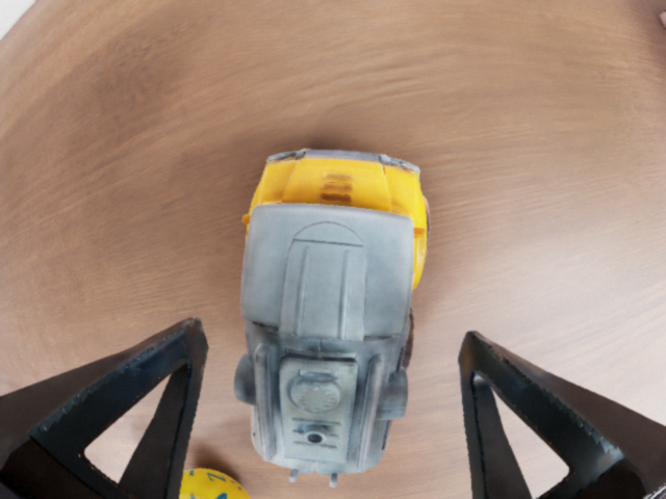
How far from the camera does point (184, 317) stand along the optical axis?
14.4 cm

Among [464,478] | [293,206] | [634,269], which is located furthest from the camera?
[464,478]

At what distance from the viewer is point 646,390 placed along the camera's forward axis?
0.130m

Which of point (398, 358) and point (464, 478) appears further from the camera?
point (464, 478)

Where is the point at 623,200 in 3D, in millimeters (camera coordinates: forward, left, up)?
(118, -167, 28)

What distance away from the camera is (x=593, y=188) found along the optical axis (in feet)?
0.391

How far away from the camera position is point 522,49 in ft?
0.370

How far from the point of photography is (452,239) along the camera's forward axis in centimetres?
12.9

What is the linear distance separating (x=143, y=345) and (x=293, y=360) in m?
0.040

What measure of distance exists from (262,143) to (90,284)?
139 millimetres

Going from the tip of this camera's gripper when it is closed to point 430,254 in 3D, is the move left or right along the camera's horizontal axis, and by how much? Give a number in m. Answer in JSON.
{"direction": "right", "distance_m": 0.043}

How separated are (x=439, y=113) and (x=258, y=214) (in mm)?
100

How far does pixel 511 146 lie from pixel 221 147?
0.447ft

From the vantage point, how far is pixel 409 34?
11.7 cm

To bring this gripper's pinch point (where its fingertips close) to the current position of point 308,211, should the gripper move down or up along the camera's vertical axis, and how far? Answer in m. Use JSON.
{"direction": "up", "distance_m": 0.039}

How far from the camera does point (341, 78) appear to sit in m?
0.123

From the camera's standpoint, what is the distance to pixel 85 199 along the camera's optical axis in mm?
141

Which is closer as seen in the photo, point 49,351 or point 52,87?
point 52,87

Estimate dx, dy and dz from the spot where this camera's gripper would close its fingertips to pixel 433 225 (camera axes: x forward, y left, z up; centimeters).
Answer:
(3.3, -4.4, 4.1)

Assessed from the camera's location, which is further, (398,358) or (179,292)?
(179,292)

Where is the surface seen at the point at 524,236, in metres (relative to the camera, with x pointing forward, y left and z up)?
(0.126, -0.091, 0.006)

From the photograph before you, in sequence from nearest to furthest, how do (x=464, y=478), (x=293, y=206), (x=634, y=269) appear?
(x=293, y=206), (x=634, y=269), (x=464, y=478)

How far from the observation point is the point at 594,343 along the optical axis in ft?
0.425

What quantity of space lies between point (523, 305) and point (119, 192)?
0.221 m

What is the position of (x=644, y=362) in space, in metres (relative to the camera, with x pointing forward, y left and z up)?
(0.128, -0.226, -0.082)

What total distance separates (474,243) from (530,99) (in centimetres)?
8.0

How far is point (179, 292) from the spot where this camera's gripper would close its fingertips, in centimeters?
9.2
